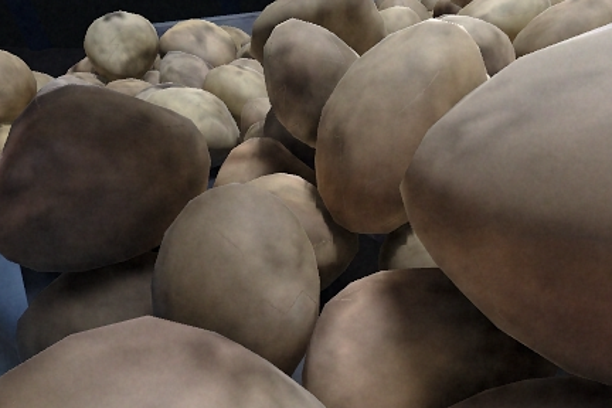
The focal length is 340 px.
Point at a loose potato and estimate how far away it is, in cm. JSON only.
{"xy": [50, 174], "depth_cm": 6.7}
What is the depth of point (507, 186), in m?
0.039
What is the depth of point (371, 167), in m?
0.088
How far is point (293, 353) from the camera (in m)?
0.071
